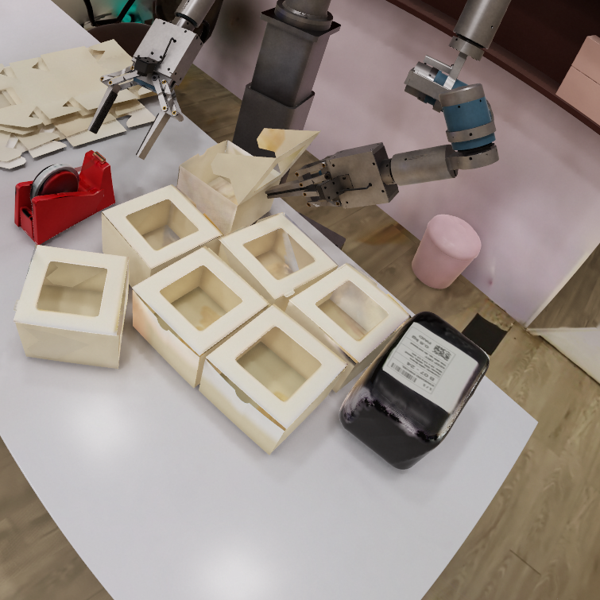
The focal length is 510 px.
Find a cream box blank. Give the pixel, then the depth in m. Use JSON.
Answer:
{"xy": [4, 106], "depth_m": 0.875}

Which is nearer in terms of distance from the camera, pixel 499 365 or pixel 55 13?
pixel 55 13

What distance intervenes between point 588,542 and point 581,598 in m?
0.232

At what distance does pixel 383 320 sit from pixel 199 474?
32.7 centimetres

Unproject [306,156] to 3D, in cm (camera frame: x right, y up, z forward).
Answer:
(3.4, 74.7, 258.3)

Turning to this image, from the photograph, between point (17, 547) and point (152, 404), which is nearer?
point (152, 404)

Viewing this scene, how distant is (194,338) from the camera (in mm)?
613

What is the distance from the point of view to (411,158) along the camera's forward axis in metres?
0.659

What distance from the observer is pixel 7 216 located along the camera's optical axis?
0.744 metres

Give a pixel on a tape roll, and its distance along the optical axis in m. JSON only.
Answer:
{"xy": [56, 176], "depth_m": 0.684}

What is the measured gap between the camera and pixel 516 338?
2.153 m

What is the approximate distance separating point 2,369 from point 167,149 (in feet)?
1.847

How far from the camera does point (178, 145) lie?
984 mm

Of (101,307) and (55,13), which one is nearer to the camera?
(101,307)

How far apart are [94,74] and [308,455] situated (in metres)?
0.950

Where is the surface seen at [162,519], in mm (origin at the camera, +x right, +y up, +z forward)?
(-158, -262, 549)

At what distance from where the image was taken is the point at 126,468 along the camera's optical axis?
57.4cm

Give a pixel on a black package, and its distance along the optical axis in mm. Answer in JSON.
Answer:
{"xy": [447, 364], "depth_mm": 653}

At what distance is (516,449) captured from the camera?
742mm

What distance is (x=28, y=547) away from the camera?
1136mm
